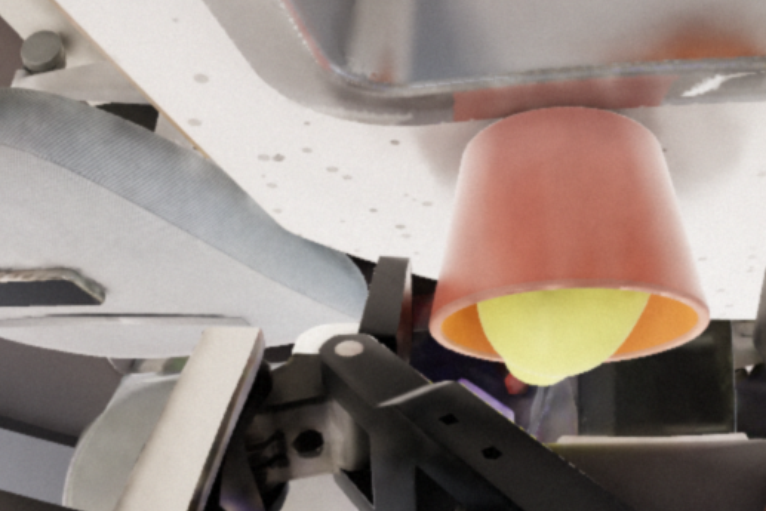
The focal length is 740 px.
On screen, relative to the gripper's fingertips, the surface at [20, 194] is higher.
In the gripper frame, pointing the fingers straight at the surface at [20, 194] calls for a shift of 33.2 centimeters to the left and 6.6 centimeters down.
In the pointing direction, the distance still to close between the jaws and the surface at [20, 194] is 25.6 centimeters.
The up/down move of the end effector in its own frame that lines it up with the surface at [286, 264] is 16.4 centimeters down.
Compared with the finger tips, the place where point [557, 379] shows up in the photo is lower.
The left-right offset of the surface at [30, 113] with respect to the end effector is 30.2 centimeters to the left.
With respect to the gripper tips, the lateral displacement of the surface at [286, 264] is 17.1 centimeters to the left.
